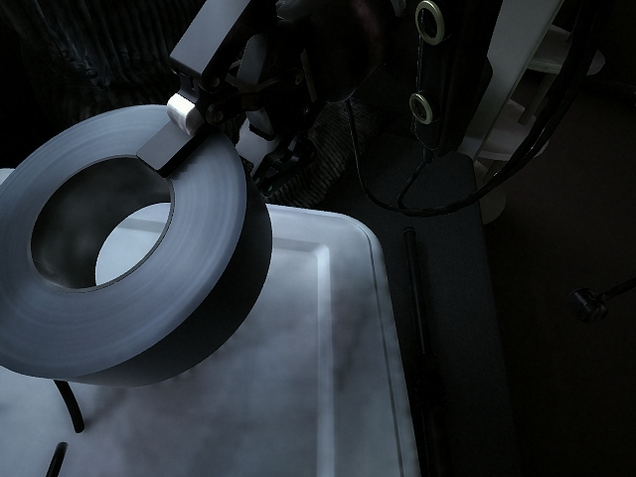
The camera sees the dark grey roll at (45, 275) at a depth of 0.189 m.
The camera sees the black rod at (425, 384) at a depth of 0.416 m.
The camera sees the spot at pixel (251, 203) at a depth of 0.194 m.
